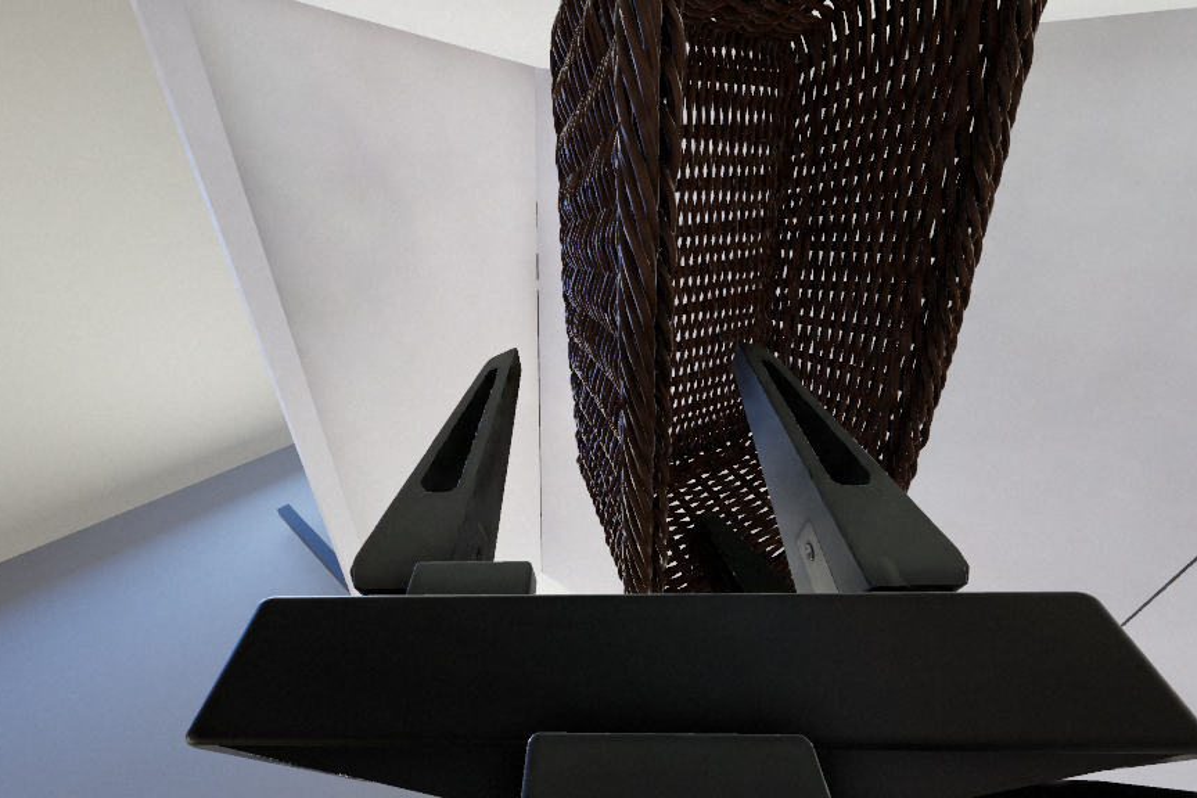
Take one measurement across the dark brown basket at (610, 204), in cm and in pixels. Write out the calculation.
Physical size ≈ 19.4 cm
Edge pixels: (562, 297), (969, 297)
Apparent size = 969 − 562 = 407 px
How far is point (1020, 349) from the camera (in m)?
0.403
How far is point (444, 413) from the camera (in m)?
0.668
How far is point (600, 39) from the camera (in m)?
0.125
